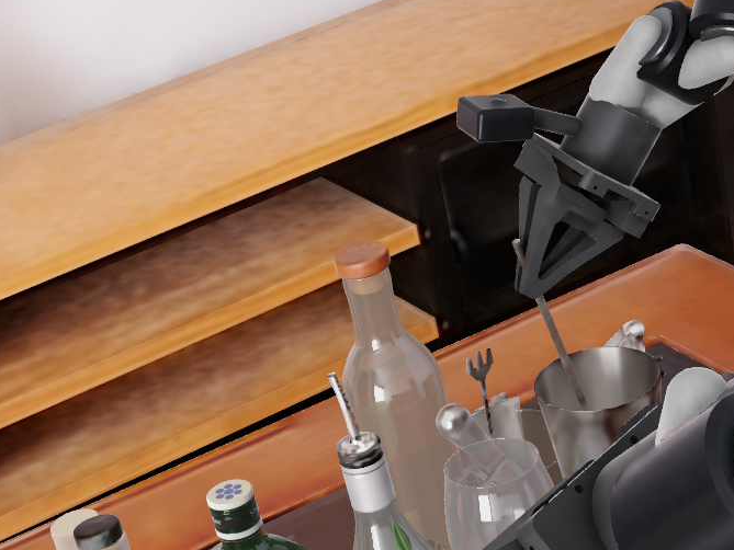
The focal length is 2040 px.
From the camera's viewpoint, the closer of pixel column 676, row 523 and pixel column 543, row 300 is pixel column 676, row 523.
Relative to the camera, the steel drinking straw at pixel column 564, row 354 sits at a depth of 1.46m.
From the lens, pixel column 493, row 103 is about 1.37m away.
